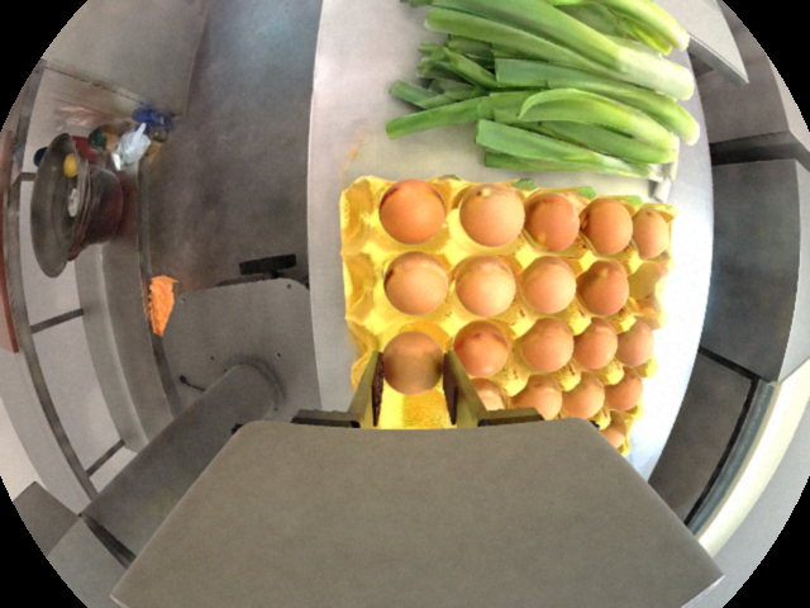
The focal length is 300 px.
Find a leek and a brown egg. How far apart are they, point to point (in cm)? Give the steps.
Leek: at (515, 145), depth ≈ 19.8 cm
Brown egg: at (411, 357), depth ≈ 18.3 cm
Difference across the image ≈ 17.3 cm
Depth difference = 19.8 - 18.3 = 1.5 cm
Straight-line distance = √(difference across the image² + depth difference²) = √(17.3² + 1.5²) = 17.4 cm
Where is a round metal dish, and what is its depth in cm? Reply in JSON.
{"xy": [66, 246], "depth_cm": 61.4}
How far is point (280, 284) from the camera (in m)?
0.681
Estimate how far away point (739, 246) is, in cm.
45.4
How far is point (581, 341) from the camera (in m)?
0.207
